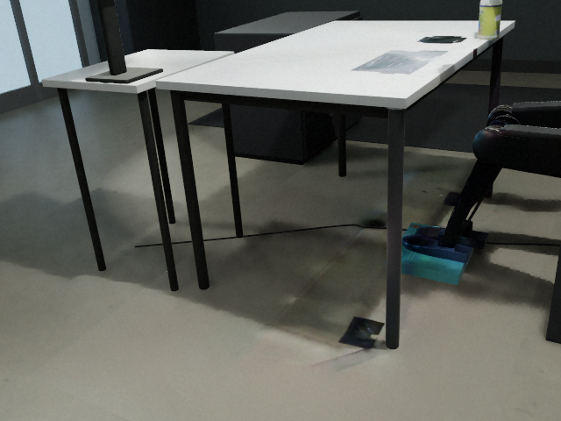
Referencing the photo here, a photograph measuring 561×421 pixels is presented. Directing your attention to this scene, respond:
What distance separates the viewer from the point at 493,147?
1.776m

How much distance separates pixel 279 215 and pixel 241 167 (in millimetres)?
678

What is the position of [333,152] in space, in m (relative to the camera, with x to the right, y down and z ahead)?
(0.301, -0.332, 3.308)

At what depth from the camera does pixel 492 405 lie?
4.900 feet

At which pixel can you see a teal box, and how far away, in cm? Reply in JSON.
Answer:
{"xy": [443, 269], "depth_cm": 202.3}

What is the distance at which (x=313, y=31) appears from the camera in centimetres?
246.1

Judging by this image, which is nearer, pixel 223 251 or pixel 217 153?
pixel 223 251

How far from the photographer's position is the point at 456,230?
79.65 inches

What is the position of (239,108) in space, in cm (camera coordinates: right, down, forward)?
(-22.4, -56.0, 317.6)

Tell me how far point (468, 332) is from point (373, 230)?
2.391 feet

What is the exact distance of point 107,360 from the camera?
1.752 meters

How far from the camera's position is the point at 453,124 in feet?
11.830

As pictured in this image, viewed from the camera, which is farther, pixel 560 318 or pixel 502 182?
pixel 502 182

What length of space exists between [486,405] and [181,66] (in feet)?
4.551

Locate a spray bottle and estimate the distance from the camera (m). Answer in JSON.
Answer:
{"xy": [490, 33], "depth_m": 1.968}

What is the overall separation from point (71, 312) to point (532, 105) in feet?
5.541

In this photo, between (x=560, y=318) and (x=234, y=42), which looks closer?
(x=560, y=318)

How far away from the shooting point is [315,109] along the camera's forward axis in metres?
1.550

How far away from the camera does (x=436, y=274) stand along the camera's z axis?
202.7 cm
